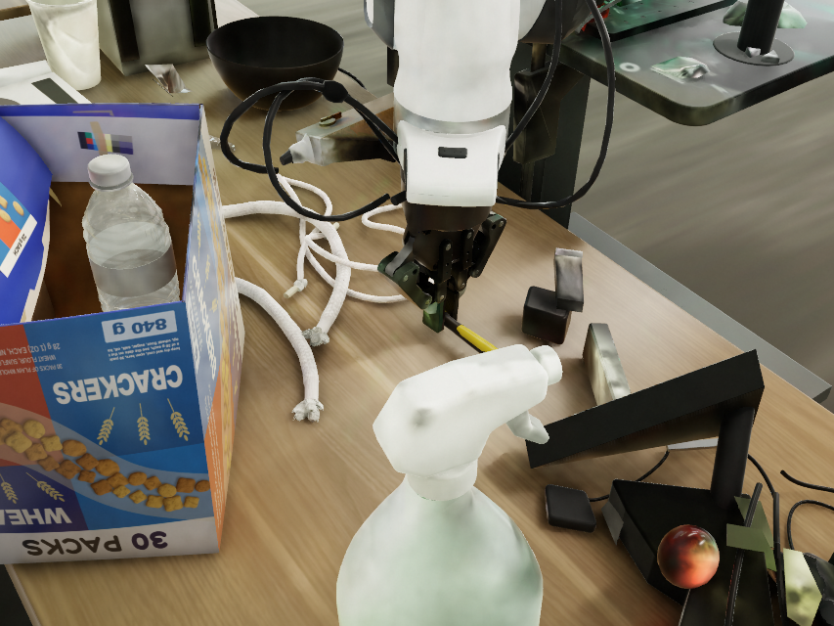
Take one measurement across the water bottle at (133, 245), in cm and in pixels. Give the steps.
True span ≈ 6.1 cm
Edge pixels: (88, 254), (171, 239)
Span in the image = sqrt((171 - 88)^2 + (254 - 239)^2) = 84 px
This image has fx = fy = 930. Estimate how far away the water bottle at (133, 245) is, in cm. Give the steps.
Depth = focal length * true span / span in the image = 930 * 6.1 / 84 = 67.5 cm
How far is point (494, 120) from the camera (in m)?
0.680
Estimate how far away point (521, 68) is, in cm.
114.6
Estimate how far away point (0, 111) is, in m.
0.696
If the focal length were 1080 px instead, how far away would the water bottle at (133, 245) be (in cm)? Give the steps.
Depth = focal length * true span / span in the image = 1080 * 6.1 / 84 = 78.4 cm
